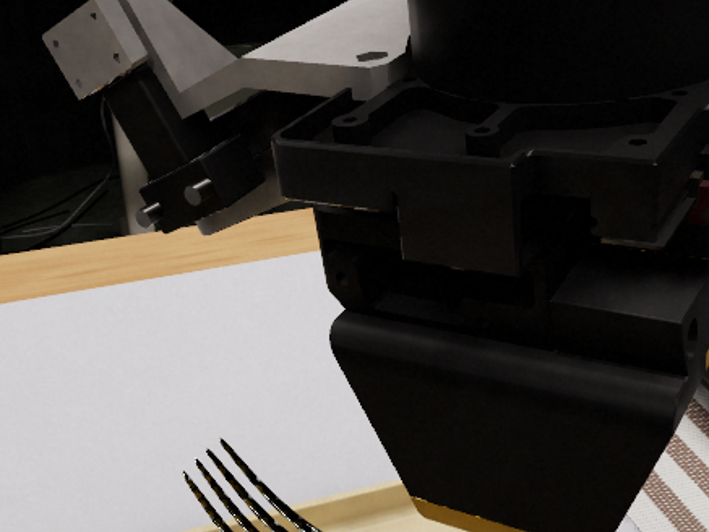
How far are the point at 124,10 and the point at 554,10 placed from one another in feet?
0.30

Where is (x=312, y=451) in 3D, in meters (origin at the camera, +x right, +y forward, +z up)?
(-0.019, 0.451, -0.083)

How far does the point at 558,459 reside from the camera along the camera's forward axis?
0.539 feet

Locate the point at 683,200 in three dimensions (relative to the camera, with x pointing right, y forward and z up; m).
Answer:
(0.046, 0.147, 0.009)

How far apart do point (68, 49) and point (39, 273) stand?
1.528 ft

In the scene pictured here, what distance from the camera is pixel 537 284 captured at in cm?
15.6

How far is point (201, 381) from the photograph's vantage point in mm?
499

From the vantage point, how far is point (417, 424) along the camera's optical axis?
0.18m

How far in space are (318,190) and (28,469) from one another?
0.33 metres

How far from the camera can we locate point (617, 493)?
0.16 meters

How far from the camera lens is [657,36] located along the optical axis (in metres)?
0.15

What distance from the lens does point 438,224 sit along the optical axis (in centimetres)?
14.8

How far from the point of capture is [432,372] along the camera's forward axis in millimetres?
169

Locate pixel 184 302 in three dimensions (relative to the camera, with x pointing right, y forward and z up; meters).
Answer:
(-0.096, 0.565, -0.020)

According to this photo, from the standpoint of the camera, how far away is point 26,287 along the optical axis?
0.63 m

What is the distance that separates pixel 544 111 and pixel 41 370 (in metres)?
0.41
